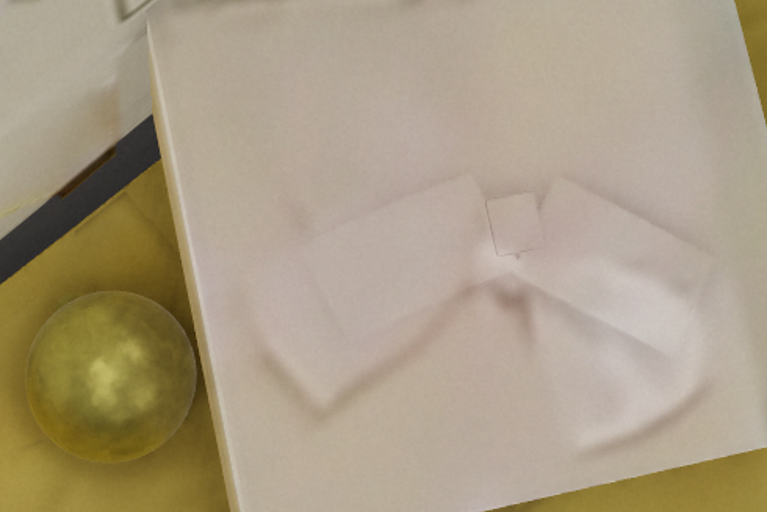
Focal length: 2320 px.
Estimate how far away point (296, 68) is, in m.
0.64
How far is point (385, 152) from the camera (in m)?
0.63
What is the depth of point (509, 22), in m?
0.65
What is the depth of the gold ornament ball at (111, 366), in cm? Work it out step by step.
Physical size ≈ 4.8 cm
Opposite edges: (111, 291), (111, 463)
Apparent size = 463 − 291 = 172 px
Depth = focal length × physical size ÷ apparent size = 2320 × 4.8 ÷ 172 = 64.7 cm
